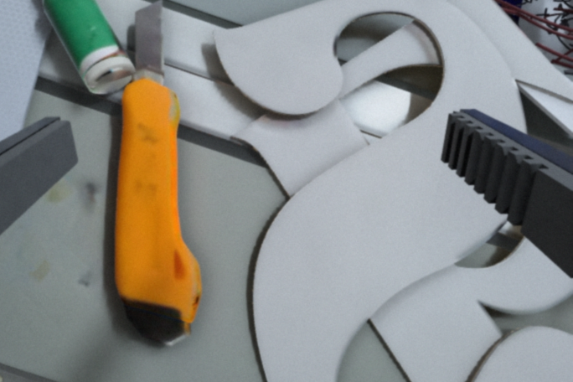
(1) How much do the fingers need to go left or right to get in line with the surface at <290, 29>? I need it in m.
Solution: right by 0.020
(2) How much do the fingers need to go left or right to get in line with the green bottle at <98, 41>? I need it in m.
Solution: left by 0.091
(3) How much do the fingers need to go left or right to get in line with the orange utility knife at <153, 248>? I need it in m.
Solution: left by 0.056
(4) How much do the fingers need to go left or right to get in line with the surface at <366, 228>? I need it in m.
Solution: right by 0.065
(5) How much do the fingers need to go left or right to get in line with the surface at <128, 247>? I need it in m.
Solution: left by 0.069
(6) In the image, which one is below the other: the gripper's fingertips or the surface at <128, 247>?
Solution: the surface at <128, 247>
